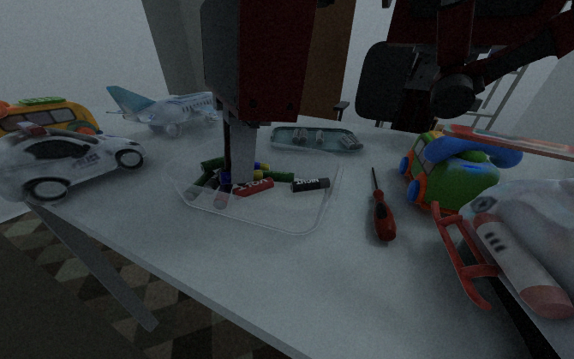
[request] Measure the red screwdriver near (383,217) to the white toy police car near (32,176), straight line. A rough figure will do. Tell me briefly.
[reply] Looks like 35 cm.
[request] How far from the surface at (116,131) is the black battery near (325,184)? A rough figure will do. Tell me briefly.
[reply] ~44 cm
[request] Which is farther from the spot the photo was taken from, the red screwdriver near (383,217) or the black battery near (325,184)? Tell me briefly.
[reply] Probably the black battery.
